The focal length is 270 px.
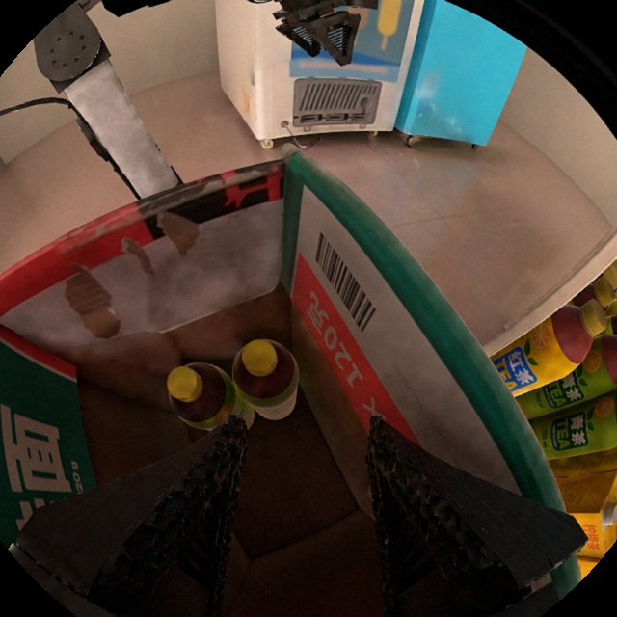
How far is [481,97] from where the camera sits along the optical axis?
0.768m

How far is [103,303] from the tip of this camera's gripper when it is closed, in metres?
0.143

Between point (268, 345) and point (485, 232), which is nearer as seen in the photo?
point (268, 345)

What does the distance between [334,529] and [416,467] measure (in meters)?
0.406

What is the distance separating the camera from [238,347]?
0.290 meters

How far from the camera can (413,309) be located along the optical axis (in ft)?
0.272

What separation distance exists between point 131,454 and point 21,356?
159mm

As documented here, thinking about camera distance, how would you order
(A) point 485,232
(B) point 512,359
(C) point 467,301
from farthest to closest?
(A) point 485,232 > (C) point 467,301 > (B) point 512,359

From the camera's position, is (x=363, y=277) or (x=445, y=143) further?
(x=445, y=143)

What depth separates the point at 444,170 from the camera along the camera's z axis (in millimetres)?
913

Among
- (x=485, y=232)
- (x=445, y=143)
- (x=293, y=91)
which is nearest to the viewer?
(x=293, y=91)

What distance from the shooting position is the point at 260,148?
0.873 meters

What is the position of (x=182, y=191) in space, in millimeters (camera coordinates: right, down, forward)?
(-60, -56, 108)

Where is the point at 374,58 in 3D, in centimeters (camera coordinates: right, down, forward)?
(22.7, -86.1, 60.6)

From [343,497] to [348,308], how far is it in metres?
0.402

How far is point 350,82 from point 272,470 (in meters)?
1.107

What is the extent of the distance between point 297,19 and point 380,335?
14.38 inches

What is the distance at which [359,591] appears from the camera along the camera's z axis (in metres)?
0.133

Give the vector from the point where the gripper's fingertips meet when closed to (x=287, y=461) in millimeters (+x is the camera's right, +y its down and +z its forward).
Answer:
(-34, 211, 303)

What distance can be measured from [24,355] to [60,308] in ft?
0.164

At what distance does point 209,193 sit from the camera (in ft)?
0.383

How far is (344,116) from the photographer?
79.5cm

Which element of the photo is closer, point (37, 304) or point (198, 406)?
point (37, 304)

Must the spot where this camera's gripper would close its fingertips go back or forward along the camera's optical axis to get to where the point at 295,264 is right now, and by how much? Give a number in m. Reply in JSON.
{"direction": "forward", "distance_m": 0.074}

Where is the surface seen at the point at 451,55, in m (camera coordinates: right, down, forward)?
(0.560, -0.989, 0.587)

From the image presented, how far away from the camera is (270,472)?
38.2 cm

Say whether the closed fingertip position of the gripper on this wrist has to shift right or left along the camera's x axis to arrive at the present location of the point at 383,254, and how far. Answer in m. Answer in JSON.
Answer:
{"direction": "right", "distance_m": 0.027}
